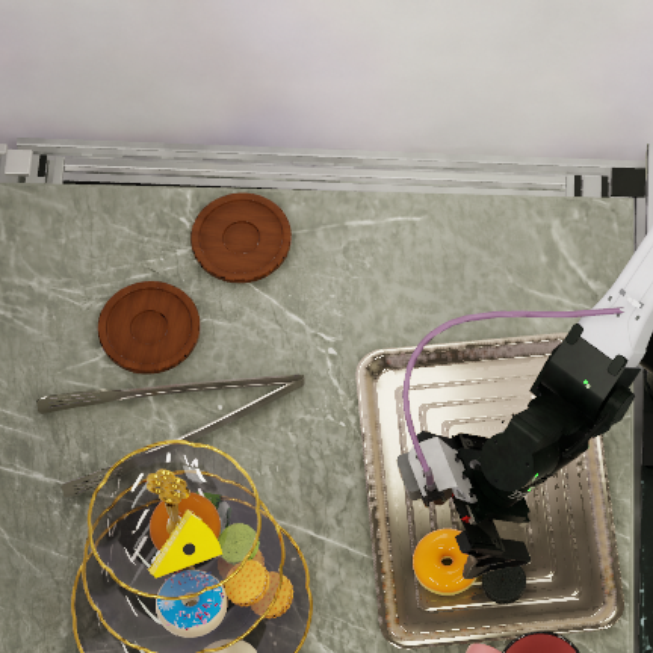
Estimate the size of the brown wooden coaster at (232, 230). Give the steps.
Actual span ≈ 11.0 cm
Opposite edges: (190, 237), (291, 237)
Apparent span = 291 - 190 = 101 px
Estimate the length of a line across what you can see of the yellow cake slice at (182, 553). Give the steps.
Actual span ≈ 6.5 cm
Opposite edges: (159, 577), (209, 527)
Apparent span = √((209 - 159)² + (577 - 527)²) = 71 px
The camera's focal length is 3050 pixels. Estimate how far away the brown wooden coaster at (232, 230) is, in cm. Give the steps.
Distance from the camera = focal length × actual span / apparent span = 3050 × 11.0 / 101 = 332.2 cm
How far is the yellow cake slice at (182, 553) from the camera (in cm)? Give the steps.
Distance from the camera = focal length × actual span / apparent span = 3050 × 6.5 / 71 = 279.2 cm
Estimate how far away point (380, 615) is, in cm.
311.5
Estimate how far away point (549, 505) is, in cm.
318.9
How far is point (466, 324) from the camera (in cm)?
328.5
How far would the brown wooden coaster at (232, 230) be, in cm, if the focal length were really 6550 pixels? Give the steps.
Distance from the camera = focal length × actual span / apparent span = 6550 × 11.0 / 101 = 713.4 cm
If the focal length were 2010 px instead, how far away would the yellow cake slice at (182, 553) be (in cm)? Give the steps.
Distance from the camera = focal length × actual span / apparent span = 2010 × 6.5 / 71 = 184.0 cm
